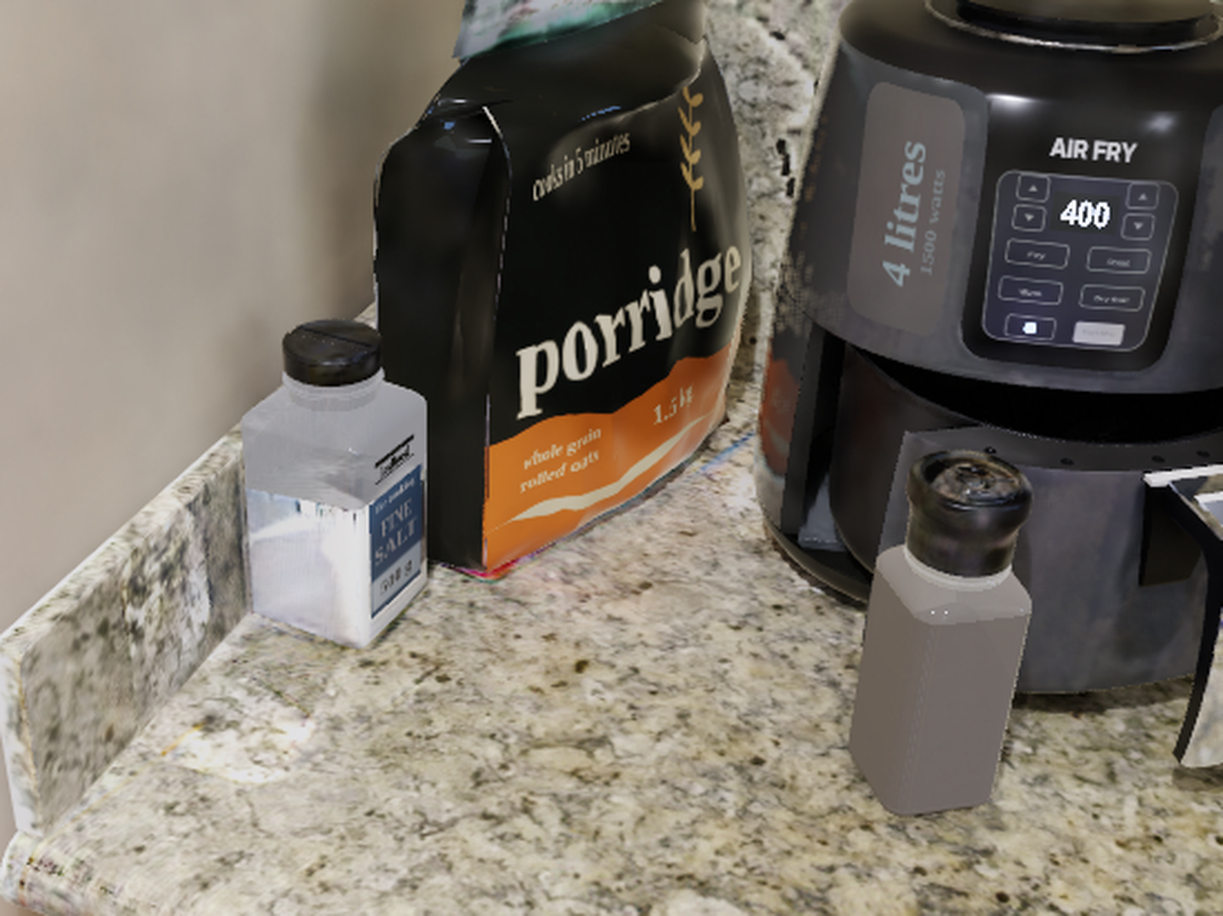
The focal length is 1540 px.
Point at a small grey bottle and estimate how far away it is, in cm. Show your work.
Pixel: (939, 630)
Opposite edges: (858, 672), (1011, 701)
Span in the image = sqrt((1011 - 858)**2 + (701 - 672)**2) = 156 px
Actual span ~ 7.2 cm
Depth = focal length * actual span / span in the image = 1540 * 7.2 / 156 = 71.1 cm
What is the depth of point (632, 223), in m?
0.925
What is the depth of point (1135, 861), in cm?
71.6
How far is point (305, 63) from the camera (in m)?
0.862
